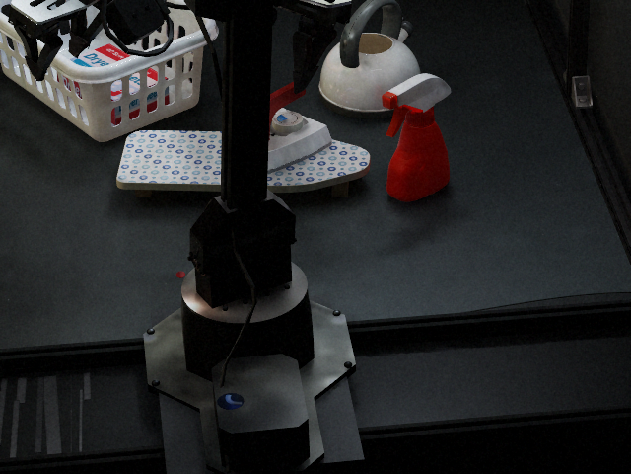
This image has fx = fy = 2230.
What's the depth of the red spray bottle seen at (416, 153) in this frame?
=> 2.45 metres.
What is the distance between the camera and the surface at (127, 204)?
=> 2.49 metres.
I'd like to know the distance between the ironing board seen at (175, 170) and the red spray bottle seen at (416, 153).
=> 0.27 metres.
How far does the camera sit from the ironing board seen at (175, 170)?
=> 2.48 metres.
